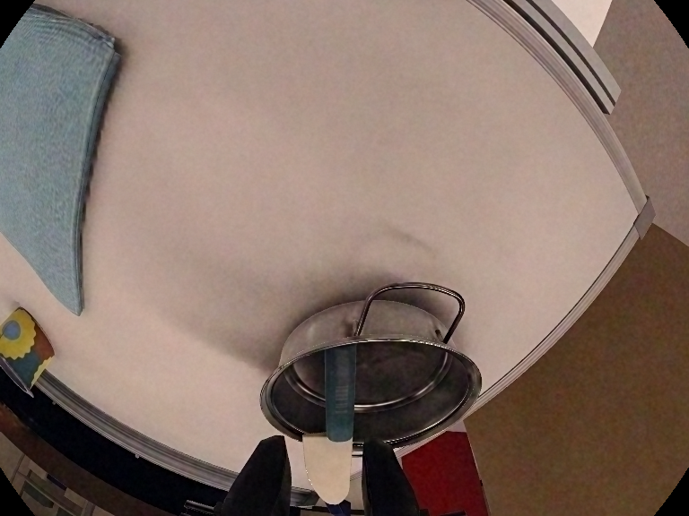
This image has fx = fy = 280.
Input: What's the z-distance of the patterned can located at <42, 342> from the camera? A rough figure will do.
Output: 14 cm from the camera.
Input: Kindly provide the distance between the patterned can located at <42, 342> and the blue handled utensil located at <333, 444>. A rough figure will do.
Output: 27 cm
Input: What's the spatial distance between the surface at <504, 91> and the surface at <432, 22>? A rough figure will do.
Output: 3 cm
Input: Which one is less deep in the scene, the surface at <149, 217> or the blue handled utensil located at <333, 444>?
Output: The closer one is the surface at <149, 217>.
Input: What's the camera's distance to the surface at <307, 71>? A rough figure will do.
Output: About 7 cm.
